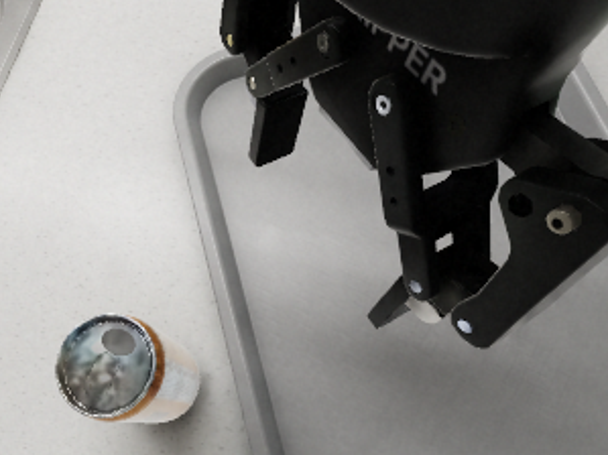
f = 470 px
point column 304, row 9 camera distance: 5.9 inches
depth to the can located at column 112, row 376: 8.7 inches
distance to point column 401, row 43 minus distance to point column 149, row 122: -10.9 inches
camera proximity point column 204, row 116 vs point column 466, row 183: point column 466, row 183
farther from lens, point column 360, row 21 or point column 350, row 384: point column 350, row 384
